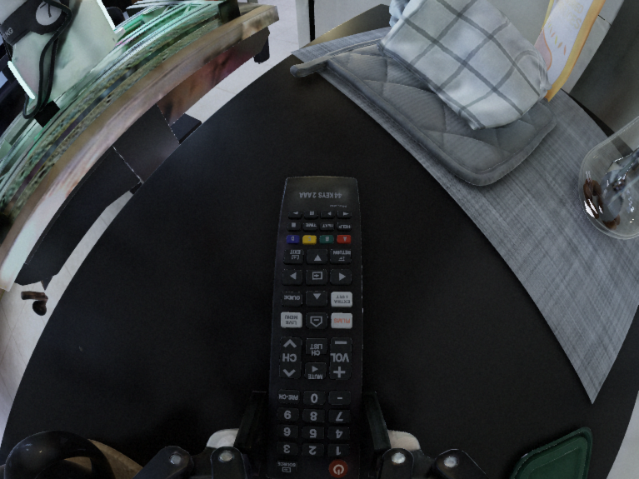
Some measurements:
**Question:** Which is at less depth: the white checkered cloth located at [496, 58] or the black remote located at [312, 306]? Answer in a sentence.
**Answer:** Of the white checkered cloth located at [496, 58] and the black remote located at [312, 306], nearest the camera position is the black remote.

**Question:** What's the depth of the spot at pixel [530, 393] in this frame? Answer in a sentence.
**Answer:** The camera's distance to the spot at pixel [530, 393] comes out to 13.1 centimeters.

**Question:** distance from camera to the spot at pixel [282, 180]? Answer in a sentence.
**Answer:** Measured from the camera, the spot at pixel [282, 180] is 19.6 centimeters away.

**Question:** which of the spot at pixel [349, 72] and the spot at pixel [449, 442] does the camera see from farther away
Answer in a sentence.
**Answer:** As for the spot at pixel [349, 72] and the spot at pixel [449, 442], the farther away is the spot at pixel [349, 72].

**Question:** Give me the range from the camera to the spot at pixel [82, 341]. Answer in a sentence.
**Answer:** From the lens, the spot at pixel [82, 341] is about 14.9 centimeters away.

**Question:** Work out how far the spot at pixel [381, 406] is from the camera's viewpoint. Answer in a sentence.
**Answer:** Along the camera's viewing axis, the spot at pixel [381, 406] is 13.7 centimeters out.

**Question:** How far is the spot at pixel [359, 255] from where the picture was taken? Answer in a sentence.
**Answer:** The estimated depth of the spot at pixel [359, 255] from the camera is 14.0 centimeters.

